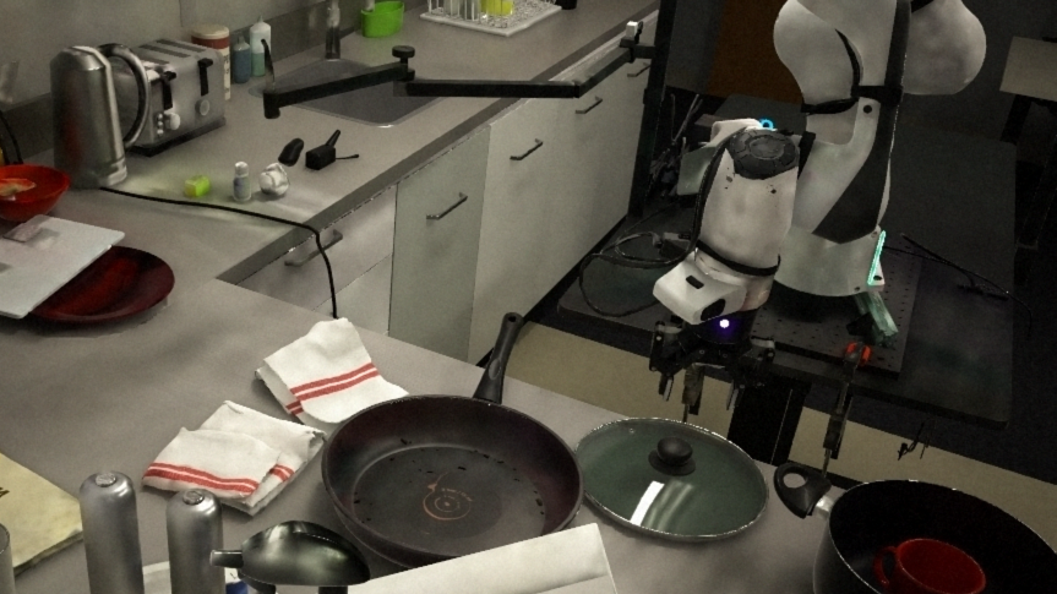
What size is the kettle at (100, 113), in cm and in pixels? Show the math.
Physical size ≈ 25.7 cm
Edges: (98, 45), (104, 187)
Size in pixels = √((104 - 98)² + (187 - 45)²) = 142 px
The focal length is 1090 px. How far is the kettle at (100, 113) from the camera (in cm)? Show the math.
Depth = focal length × physical size / size in pixels = 1090 × 25.7 / 142 = 197.3 cm
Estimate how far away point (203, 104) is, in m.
2.27
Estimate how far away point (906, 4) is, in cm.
108.0
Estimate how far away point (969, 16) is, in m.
1.31
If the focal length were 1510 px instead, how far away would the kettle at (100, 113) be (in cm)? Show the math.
Depth = focal length × physical size / size in pixels = 1510 × 25.7 / 142 = 273.3 cm
